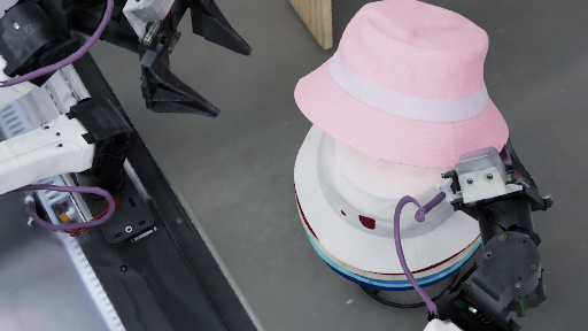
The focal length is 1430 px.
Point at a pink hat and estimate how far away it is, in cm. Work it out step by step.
Pixel: (404, 110)
Edges: (328, 59), (497, 108)
Span in the image = √((497 - 328)² + (108 - 59)²) = 176 px
Real span ≈ 19.5 cm
Depth = focal length · real span / span in the image = 1430 · 19.5 / 176 = 158.4 cm
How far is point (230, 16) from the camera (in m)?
2.094
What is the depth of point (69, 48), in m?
1.622
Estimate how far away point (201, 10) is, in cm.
165.6
